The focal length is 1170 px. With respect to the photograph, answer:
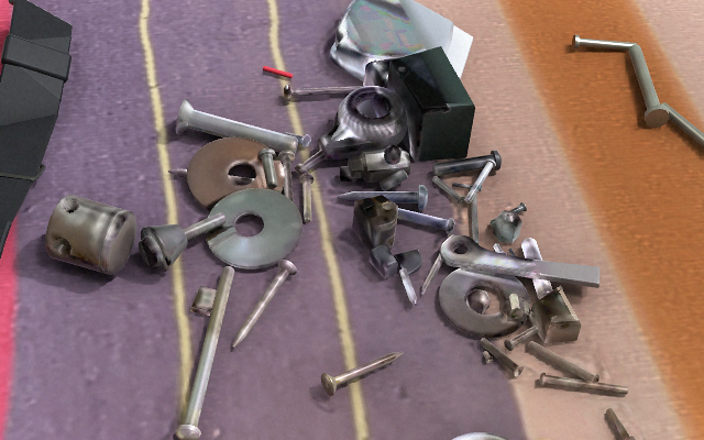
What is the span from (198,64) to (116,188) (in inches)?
2.54

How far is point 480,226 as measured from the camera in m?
0.351

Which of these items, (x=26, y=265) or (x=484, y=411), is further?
(x=26, y=265)

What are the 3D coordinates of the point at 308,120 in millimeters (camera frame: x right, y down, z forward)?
(-14, -32, 380)

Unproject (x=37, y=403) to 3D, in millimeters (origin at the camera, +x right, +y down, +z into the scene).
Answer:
(-80, 47, 297)

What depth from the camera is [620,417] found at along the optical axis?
305mm

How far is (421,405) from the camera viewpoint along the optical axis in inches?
11.97

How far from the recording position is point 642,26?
1.400 feet

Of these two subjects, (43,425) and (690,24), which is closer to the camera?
(43,425)

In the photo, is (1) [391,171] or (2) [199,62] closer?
(1) [391,171]

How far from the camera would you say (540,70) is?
1.329ft

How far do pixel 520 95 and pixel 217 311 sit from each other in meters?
0.140

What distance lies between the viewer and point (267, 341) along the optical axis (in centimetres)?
31.6

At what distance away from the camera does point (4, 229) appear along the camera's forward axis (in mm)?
327

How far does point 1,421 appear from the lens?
0.961ft

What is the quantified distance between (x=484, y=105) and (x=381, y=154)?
0.054m

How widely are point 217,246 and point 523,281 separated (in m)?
0.089
